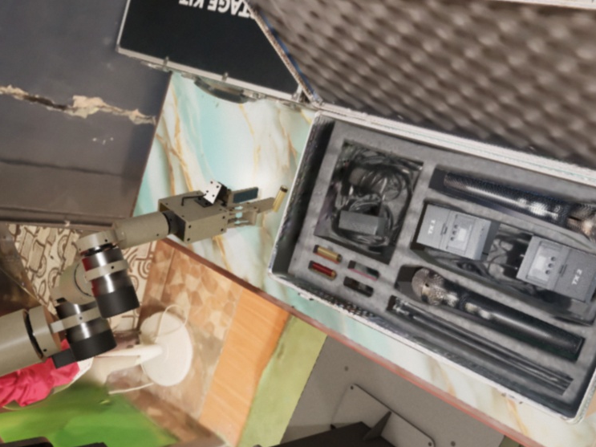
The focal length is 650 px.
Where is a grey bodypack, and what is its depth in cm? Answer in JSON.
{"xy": [569, 271], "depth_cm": 81.3}
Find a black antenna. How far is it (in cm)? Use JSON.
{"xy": [417, 318], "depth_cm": 93.4}
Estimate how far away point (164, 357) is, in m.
2.450
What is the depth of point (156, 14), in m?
1.201
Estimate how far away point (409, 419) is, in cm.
151.8
